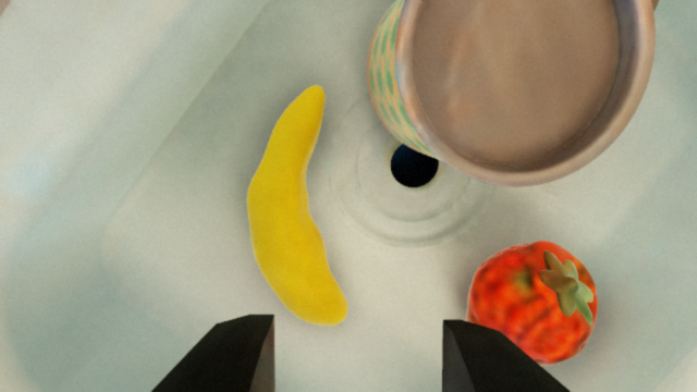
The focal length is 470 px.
Input: Determine if the end effector, advanced 9 centimeters along its pointing direction, would still be short of the yellow banana.
Output: no
Input: Determine if the end effector, advanced 4 centimeters along its pointing direction, would still be short of pixel (471,84).
Output: no
Input: Determine if the end effector, advanced 2 centimeters along its pointing direction, would still be short of pixel (597,371).
Output: yes
